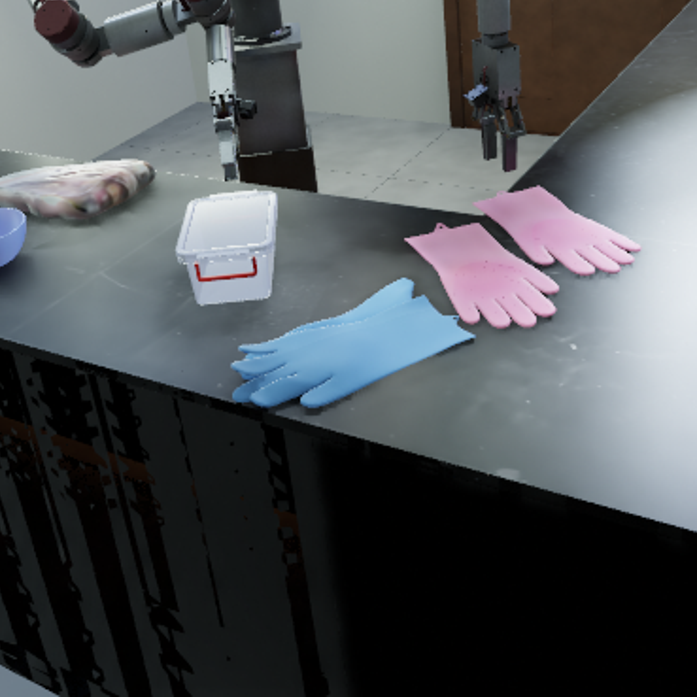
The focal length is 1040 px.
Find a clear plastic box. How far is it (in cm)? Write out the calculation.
Location: (229, 280)
Edge pixels: (190, 283), (273, 271)
Span in pixels = √((273 − 190)² + (283 − 271)²) = 84 px
Actual span ≈ 12.3 cm
Distance = focal length × actual span / span in pixels = 1040 × 12.3 / 84 = 152.3 cm
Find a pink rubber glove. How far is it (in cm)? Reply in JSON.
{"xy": [467, 284], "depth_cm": 149.0}
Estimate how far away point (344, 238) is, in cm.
168.9
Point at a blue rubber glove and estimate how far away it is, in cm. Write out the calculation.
Location: (416, 323)
Edge pixels: (238, 388), (458, 326)
Span in pixels = √((458 − 238)² + (388 − 326)²) = 229 px
Actual span ≈ 31.3 cm
Distance = focal length × actual span / span in pixels = 1040 × 31.3 / 229 = 142.1 cm
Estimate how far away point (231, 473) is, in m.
1.371
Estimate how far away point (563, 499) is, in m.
1.081
